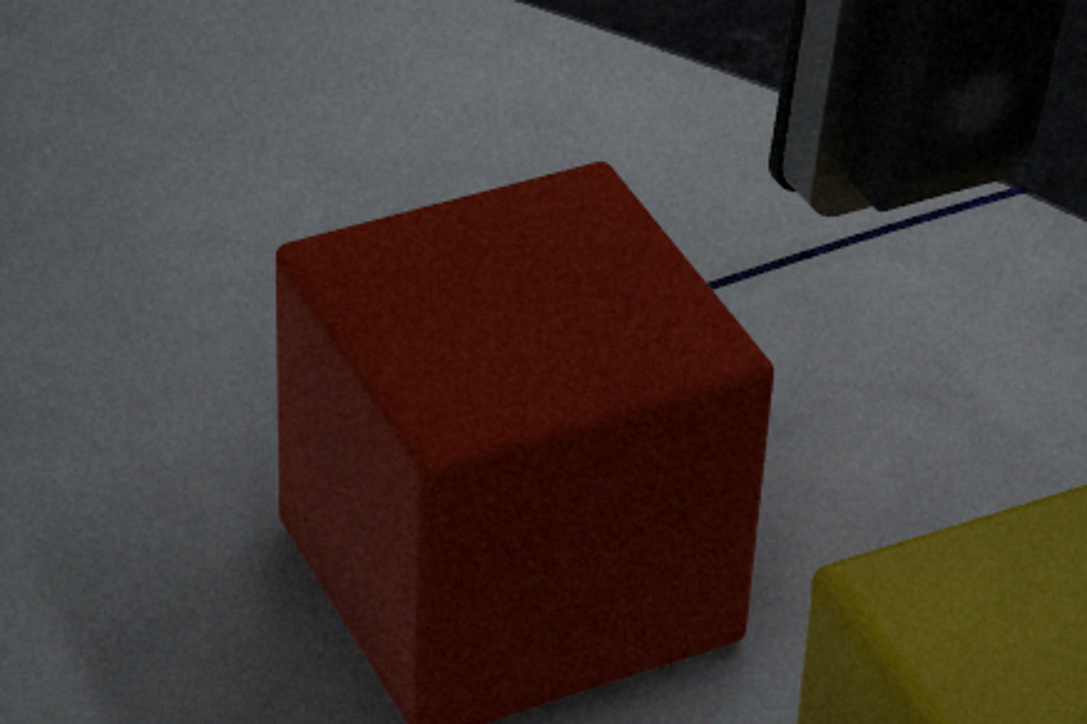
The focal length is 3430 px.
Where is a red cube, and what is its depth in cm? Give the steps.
Pixel: (578, 473)
Endpoints: (462, 196), (590, 689)
Size in the image = sqrt((590 - 462)^2 + (689 - 196)^2) = 509 px
Actual size: about 6.8 cm
Depth = focal length * actual size / size in the image = 3430 * 6.8 / 509 = 45.8 cm
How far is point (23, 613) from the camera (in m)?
0.468
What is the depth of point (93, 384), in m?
0.505
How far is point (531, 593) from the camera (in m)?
0.442
